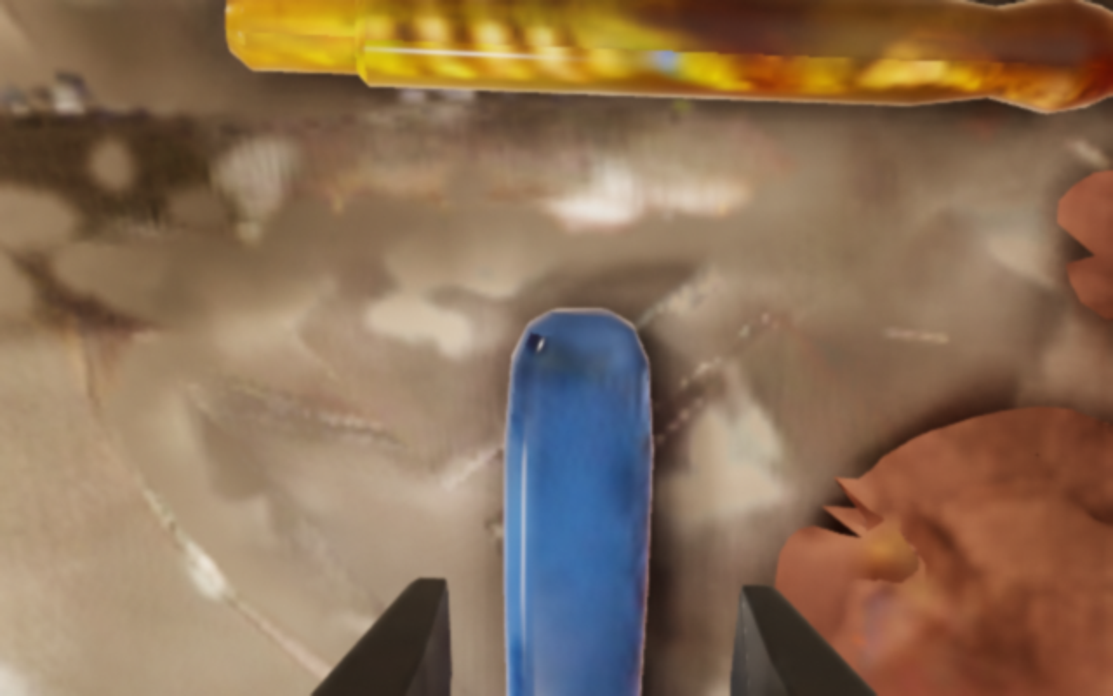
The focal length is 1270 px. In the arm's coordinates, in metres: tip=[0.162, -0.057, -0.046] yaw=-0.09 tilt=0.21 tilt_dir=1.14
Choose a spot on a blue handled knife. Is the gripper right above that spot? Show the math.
Blue handled knife: pixel (595, 507)
Spot straight below the gripper: (579, 544)
Error right in the image ≈ 0.002 m
Error up in the image ≈ 0.004 m
Image right, in the arm's axes = (cos(yaw), sin(yaw)) = (cos(-0.09), sin(-0.09)) = (0.996, -0.090)
Image up, in the arm's axes = (-sin(yaw), cos(yaw)) = (0.090, 0.996)
Move = error right · image right + error up · image up = 0.002 · (0.996, -0.090) + 0.004 · (0.090, 0.996) = (0.002, 0.004) m
New position = tip + move = (0.162, -0.057) + (0.002, 0.004) = (0.164, -0.053) m
Distance to move = √(0.002² + 0.004²) = 0.004 m
Lined up (within 0.02 m)? 0.004 < 0.02, so yes
